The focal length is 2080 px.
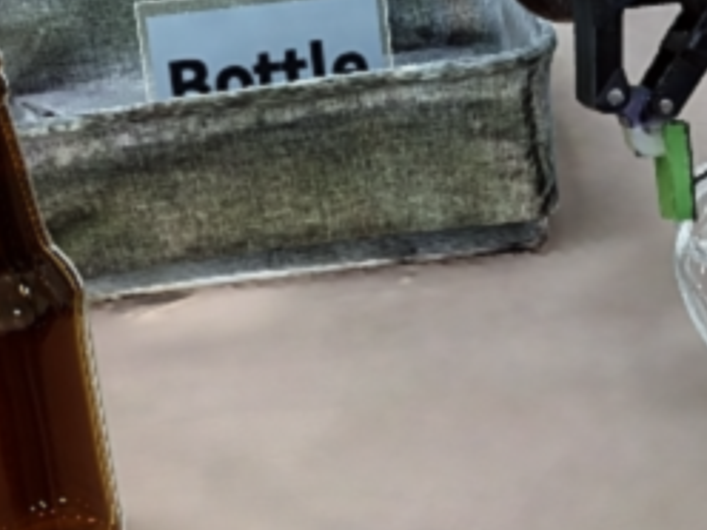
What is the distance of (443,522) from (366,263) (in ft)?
0.643

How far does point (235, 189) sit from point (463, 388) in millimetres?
148

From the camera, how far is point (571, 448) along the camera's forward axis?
30.79 inches

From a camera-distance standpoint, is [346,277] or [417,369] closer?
[417,369]

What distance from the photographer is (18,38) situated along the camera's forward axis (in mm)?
1094

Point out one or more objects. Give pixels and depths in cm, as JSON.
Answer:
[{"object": "brown glass bottle", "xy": [55, 474], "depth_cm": 71.2}]

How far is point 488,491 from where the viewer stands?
2.502 ft

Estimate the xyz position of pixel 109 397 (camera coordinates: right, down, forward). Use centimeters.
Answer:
(-9.9, 5.4, 84.6)

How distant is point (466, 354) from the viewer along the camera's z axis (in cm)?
85.0

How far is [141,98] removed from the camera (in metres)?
1.089

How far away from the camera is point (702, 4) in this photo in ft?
2.453

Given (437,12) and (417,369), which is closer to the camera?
(417,369)

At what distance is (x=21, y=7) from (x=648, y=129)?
44.1 centimetres

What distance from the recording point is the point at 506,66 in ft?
2.902

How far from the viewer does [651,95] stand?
2.457ft

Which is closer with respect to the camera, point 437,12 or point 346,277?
point 346,277

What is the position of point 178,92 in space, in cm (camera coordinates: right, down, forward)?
(-8.6, -8.5, 102.1)

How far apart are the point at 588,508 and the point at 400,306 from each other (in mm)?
172
